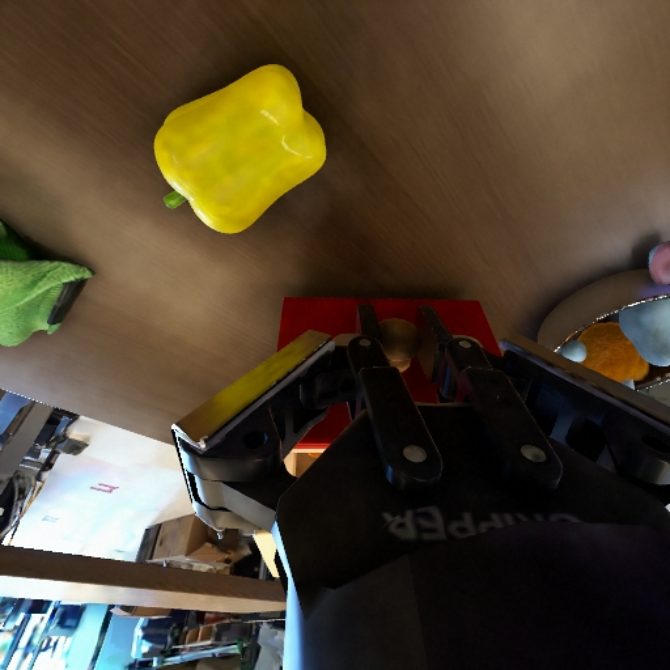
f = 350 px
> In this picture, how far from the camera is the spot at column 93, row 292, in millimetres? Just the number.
216
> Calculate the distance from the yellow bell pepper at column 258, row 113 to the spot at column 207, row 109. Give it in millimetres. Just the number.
18
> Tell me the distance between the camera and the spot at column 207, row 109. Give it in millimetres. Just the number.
116
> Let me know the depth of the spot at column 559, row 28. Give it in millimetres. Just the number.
126
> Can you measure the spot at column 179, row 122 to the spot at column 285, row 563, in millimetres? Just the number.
132
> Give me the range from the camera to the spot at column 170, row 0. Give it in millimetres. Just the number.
121
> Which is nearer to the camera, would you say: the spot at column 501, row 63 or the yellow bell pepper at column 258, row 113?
yellow bell pepper at column 258, row 113
